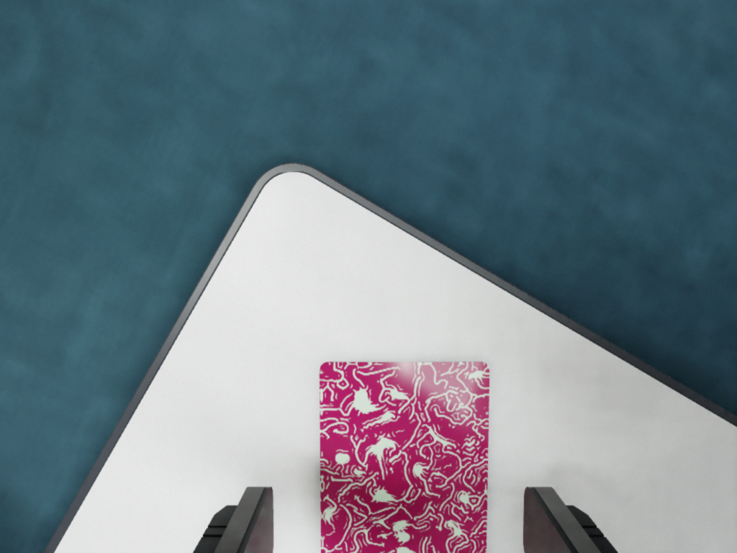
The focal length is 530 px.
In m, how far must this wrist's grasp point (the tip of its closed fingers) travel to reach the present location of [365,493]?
0.025

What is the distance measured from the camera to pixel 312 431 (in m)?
0.177

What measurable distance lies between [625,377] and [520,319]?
0.040 metres

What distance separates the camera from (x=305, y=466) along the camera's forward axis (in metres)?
0.178

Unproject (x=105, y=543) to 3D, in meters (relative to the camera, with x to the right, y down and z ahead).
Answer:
(-0.090, 0.091, 0.180)

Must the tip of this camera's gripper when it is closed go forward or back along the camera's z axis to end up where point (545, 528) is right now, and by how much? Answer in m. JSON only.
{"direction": "back", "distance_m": 0.020}

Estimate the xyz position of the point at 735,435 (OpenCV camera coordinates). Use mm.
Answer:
(123, 53, 177)

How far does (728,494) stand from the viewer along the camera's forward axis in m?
0.179

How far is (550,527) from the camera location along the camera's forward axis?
0.428 ft

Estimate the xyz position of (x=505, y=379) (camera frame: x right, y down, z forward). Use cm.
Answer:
(4.6, 3.4, 17.6)

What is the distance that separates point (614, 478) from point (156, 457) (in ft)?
0.507

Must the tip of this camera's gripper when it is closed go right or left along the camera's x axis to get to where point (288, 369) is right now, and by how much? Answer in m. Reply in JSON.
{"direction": "left", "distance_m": 0.035}

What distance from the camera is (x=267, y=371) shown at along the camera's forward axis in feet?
0.576

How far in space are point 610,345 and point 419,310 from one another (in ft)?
0.211

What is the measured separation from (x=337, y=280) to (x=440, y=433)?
6.1 cm

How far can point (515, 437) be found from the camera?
0.582ft

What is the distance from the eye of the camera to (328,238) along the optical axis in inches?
6.77

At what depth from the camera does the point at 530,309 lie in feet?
0.570

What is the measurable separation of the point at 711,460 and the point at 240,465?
0.521ft

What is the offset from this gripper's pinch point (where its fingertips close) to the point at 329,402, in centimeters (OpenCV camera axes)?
(-2.2, -2.8, 2.1)

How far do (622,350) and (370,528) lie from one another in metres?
0.103

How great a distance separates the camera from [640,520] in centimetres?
18.0
